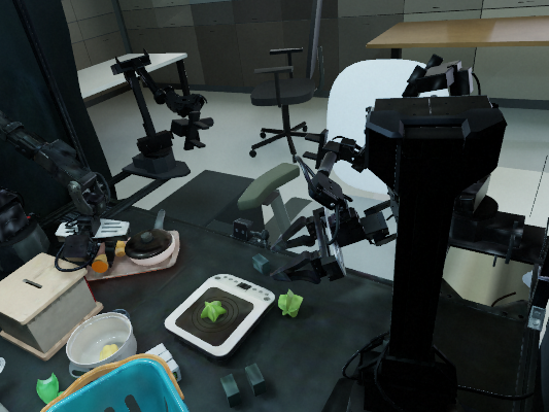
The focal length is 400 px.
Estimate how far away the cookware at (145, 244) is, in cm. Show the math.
True size ~ 11.5 cm
Edges: (124, 251), (171, 236)
Apparent size = sqrt((171 - 124)**2 + (251 - 236)**2) = 49 px
Distance = focal length * true size / apparent size = 400 * 11.5 / 49 = 93.9 cm
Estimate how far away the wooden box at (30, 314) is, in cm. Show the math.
True size ~ 21.2 cm
Edges: (1, 336), (85, 277)
Apparent size = sqrt((85 - 1)**2 + (336 - 277)**2) = 103 px
Distance = focal length * true size / apparent size = 400 * 21.2 / 103 = 82.3 cm
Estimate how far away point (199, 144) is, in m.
1.004
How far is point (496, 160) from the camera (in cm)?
30.4
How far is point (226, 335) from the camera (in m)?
0.712
